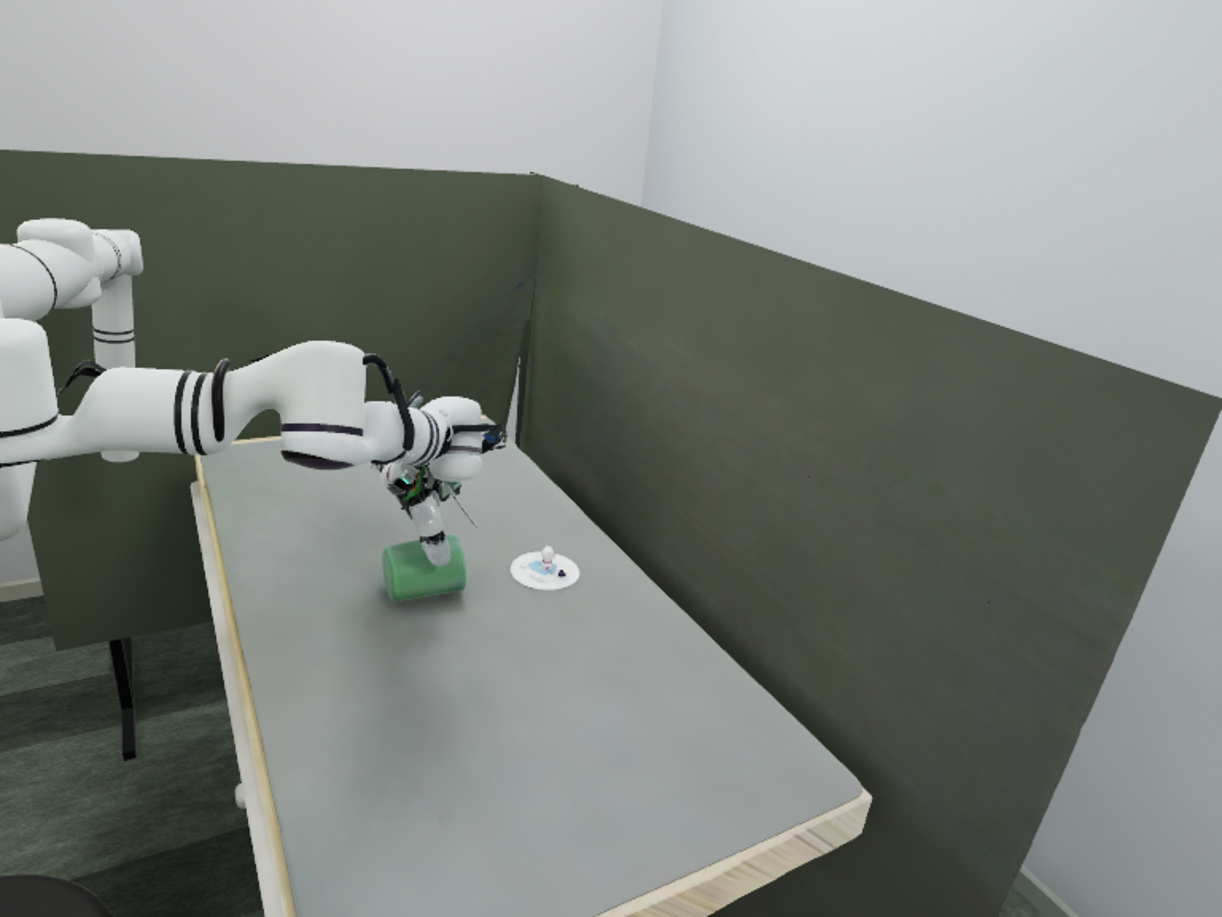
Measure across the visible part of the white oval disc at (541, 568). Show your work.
Actual size ≈ 10.5 cm
Endpoints: (511, 568), (577, 568)
Size in the image = 577 − 511 = 66 px
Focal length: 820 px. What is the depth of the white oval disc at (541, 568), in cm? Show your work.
Depth = focal length × actual size ÷ size in the image = 820 × 10.5 ÷ 66 = 130.5 cm
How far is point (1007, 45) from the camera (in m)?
1.583
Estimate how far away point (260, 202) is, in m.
1.663
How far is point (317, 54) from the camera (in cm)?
216.4
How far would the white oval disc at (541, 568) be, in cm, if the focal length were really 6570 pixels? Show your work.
Depth = focal length × actual size ÷ size in the image = 6570 × 10.5 ÷ 66 = 1045.2 cm
